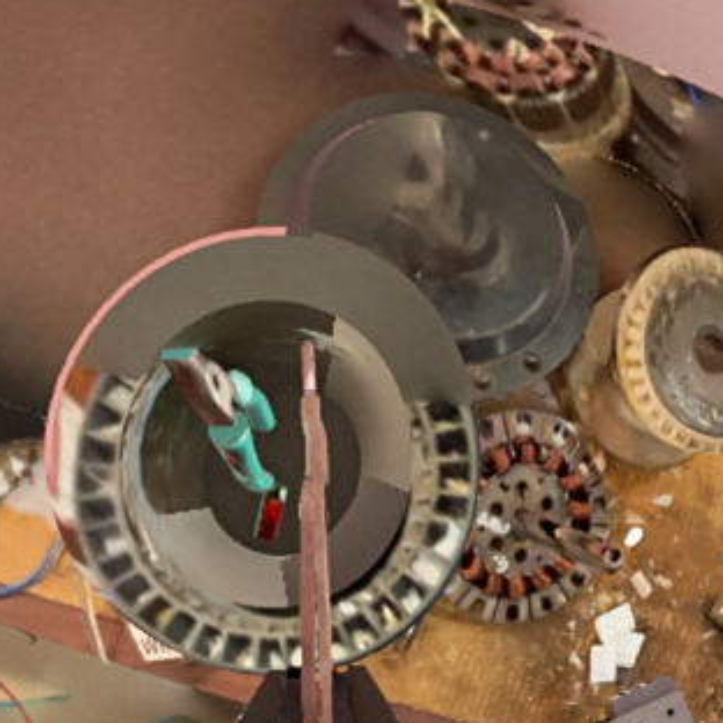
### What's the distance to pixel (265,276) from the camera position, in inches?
10.6 in.

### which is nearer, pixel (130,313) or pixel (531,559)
Pixel (130,313).

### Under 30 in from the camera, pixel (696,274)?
Yep.

